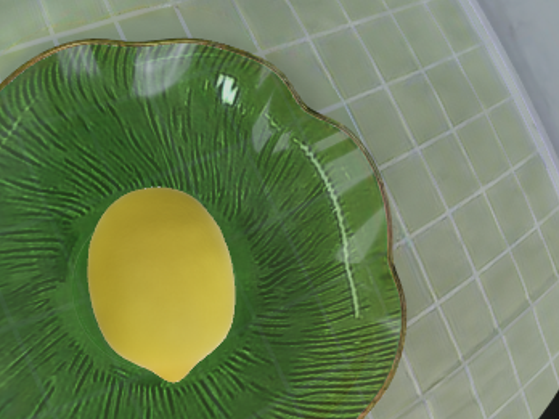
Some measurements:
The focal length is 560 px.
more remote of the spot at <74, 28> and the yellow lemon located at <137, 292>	the spot at <74, 28>
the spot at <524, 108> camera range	39.3 cm
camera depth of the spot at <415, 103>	35.2 cm
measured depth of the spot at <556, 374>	36.3 cm
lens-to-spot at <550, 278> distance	37.3 cm
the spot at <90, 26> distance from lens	28.1 cm
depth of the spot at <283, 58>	32.2 cm
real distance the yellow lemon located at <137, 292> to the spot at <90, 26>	15.8 cm
